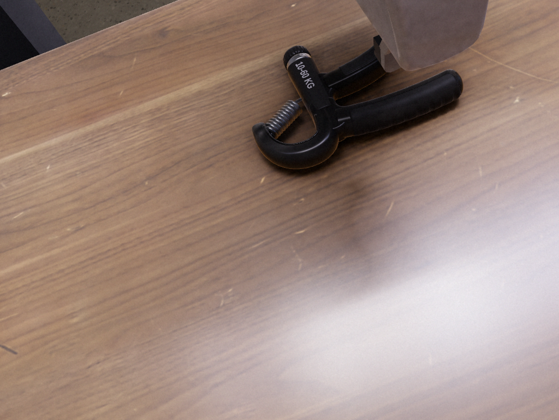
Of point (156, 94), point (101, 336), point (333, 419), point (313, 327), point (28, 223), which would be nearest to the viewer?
point (333, 419)

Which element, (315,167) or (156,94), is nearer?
(315,167)

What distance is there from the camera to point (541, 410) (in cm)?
31.8

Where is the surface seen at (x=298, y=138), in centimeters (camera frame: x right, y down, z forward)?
(1.5, -5.6, 43.4)

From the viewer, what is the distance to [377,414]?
0.333 m

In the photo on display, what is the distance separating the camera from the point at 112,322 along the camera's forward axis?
393 mm

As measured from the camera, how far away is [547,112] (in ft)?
1.320

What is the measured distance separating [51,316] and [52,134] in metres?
0.166

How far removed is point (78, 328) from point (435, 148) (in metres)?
0.286

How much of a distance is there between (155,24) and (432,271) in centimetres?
34.0

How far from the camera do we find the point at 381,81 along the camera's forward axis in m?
0.443

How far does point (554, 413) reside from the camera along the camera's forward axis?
31.6 cm

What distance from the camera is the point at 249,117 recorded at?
0.452 metres

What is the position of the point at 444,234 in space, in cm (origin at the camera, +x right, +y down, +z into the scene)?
(11.1, 1.6, 37.6)

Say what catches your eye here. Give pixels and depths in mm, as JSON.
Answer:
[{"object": "black grip strengthener", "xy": [389, 114], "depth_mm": 405}]

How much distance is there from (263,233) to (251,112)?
109 mm

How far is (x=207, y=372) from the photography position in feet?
1.196

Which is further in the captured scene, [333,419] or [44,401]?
[44,401]
